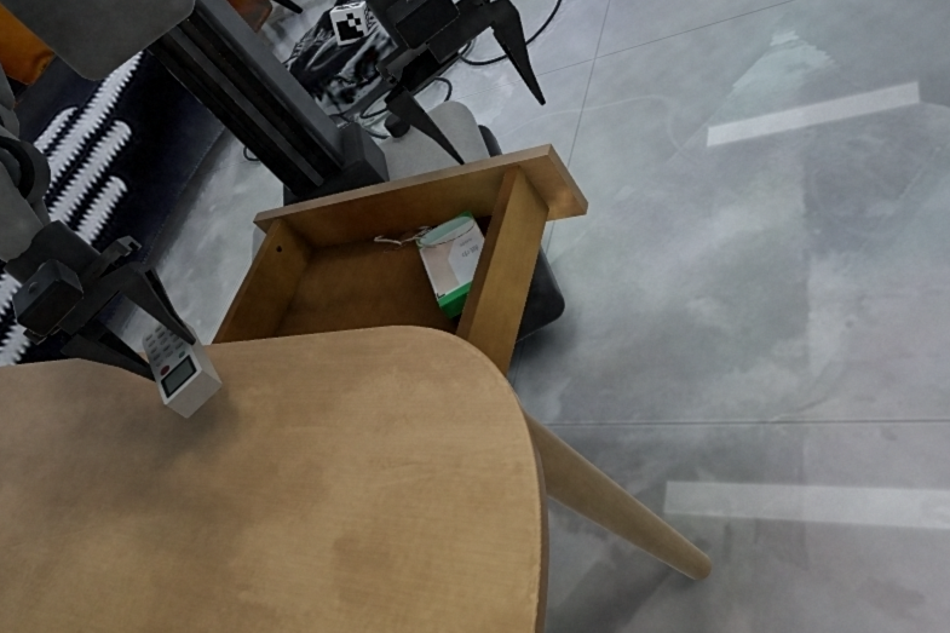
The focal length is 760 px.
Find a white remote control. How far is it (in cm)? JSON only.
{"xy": [177, 375], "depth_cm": 62.4}
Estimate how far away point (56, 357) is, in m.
1.66
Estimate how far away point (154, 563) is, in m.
0.59
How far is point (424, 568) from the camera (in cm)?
45.9
